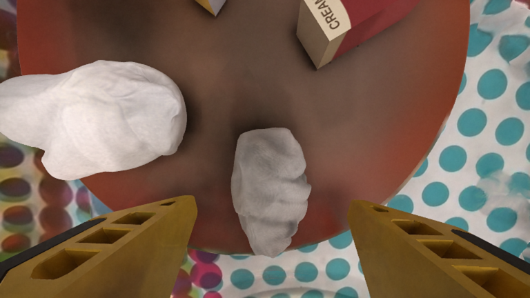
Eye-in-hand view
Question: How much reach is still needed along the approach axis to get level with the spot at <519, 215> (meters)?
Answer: Around 0.060 m.

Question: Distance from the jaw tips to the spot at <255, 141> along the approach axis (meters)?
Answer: Around 0.016 m.

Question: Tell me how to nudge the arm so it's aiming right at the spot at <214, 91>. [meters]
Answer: Left 0.040 m, up 0.048 m.

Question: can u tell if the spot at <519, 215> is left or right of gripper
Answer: Right.

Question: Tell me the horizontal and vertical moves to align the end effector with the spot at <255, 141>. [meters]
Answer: Left 0.008 m, up 0.029 m.

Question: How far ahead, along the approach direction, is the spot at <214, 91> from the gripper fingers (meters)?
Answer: Around 0.056 m.

